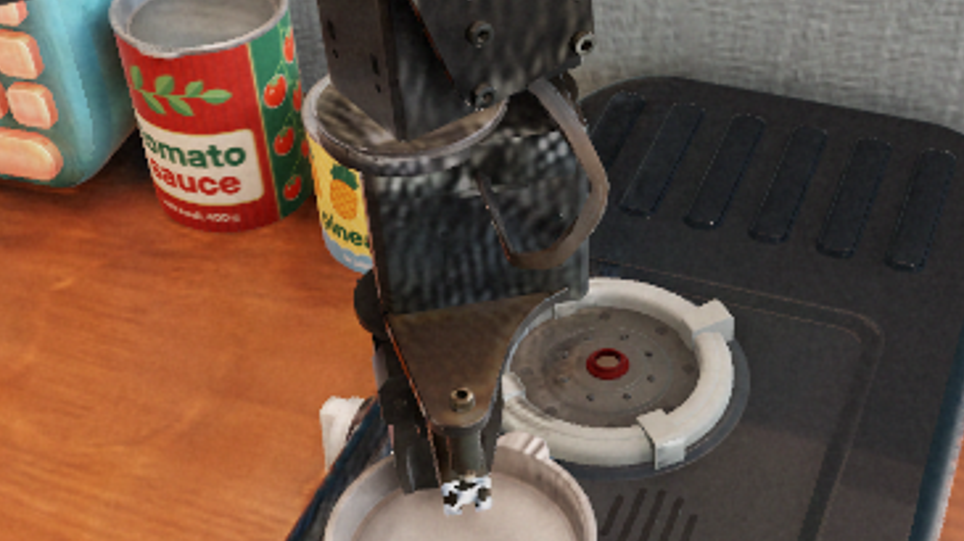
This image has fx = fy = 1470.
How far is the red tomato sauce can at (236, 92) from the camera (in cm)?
55.1
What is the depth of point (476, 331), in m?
0.32
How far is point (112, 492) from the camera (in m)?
0.49
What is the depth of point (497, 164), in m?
0.30
